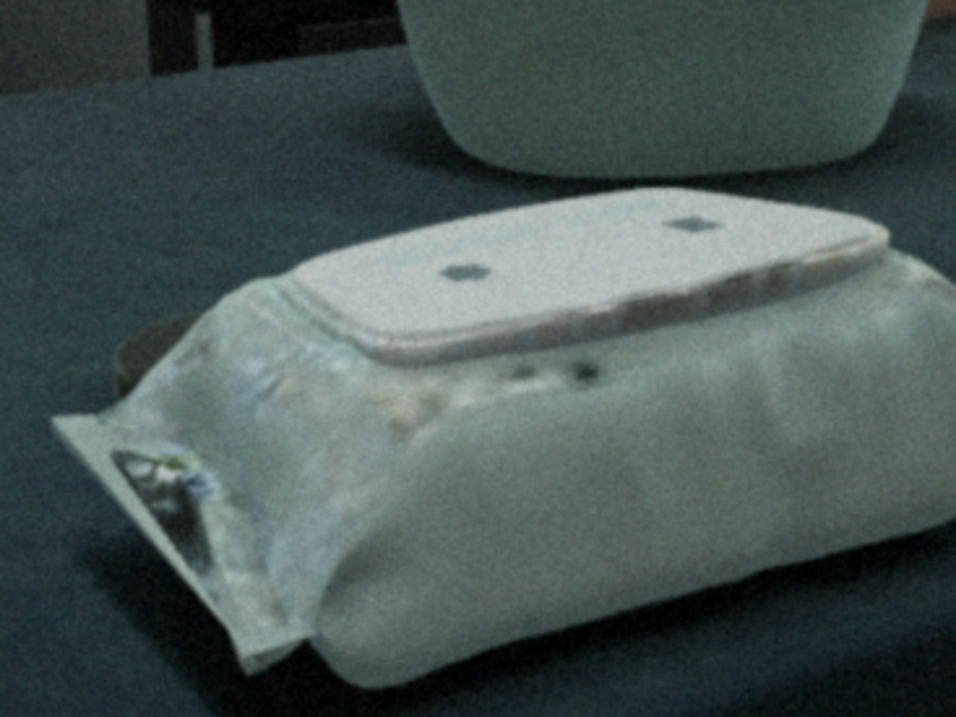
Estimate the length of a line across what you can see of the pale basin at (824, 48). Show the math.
Actual size: about 20.3 cm
Edge pixels: (411, 51), (921, 21)
Size in pixels = sqrt((921 - 411)^2 + (51 - 21)^2) = 511 px
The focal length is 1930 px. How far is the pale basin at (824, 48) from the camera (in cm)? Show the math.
Depth = focal length * actual size / size in pixels = 1930 * 20.3 / 511 = 76.7 cm
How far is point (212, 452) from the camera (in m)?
0.384
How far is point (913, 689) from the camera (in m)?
0.388
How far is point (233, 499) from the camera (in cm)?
36.5
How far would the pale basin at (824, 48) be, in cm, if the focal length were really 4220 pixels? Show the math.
Depth = focal length * actual size / size in pixels = 4220 * 20.3 / 511 = 167.6 cm
